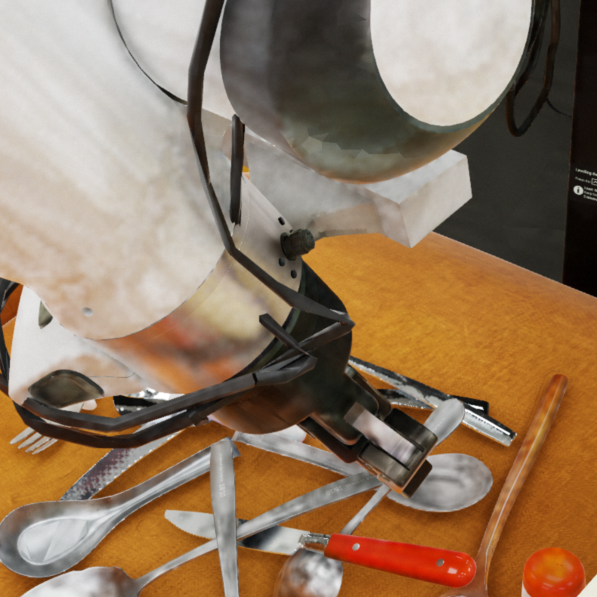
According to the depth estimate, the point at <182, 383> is 43.4 centimeters from the camera.
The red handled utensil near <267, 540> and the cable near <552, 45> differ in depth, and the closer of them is the red handled utensil.
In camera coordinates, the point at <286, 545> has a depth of 59.8 centimeters.
